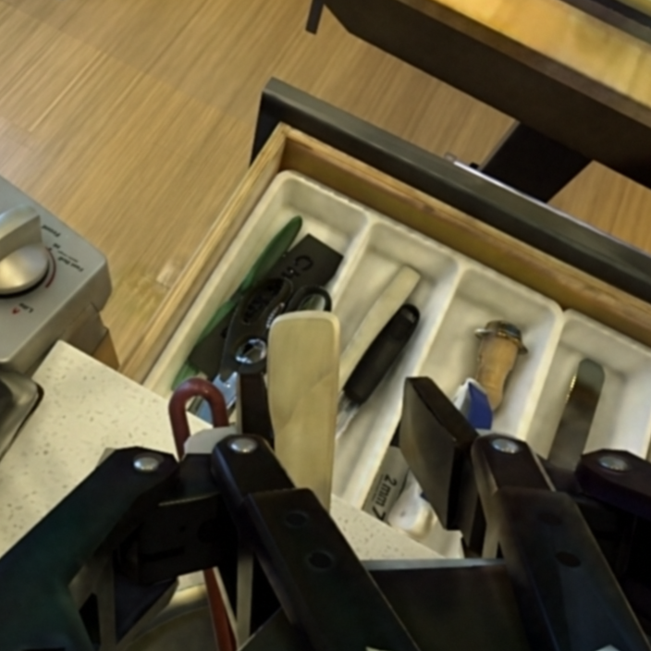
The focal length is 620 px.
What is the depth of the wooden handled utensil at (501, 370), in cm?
54.4
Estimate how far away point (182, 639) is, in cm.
31.9
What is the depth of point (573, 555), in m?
0.085
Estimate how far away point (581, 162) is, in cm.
64.8
